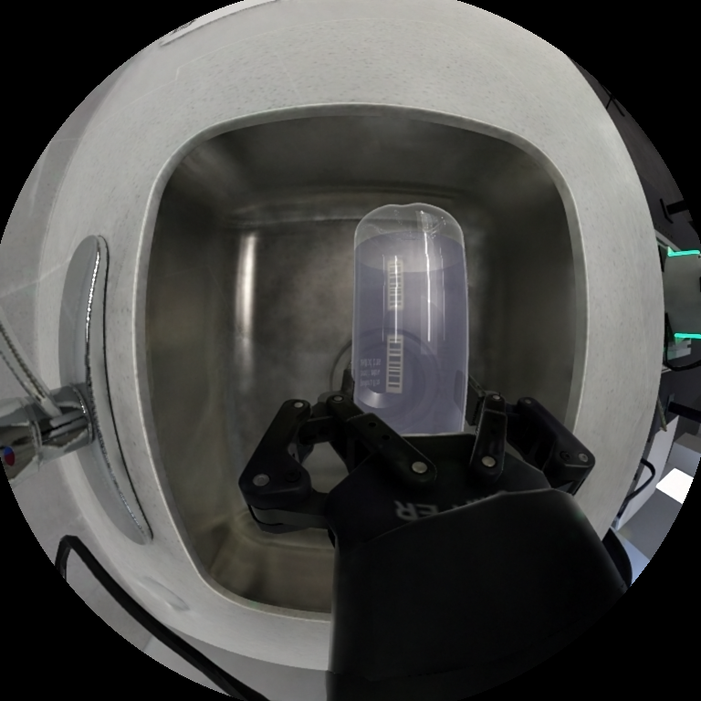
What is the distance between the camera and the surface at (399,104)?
approximately 93 millimetres
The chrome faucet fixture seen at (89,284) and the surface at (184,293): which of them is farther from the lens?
the surface at (184,293)
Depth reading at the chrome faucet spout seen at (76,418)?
approximately 85 millimetres
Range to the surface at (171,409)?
approximately 153 millimetres
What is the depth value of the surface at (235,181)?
approximately 175 millimetres
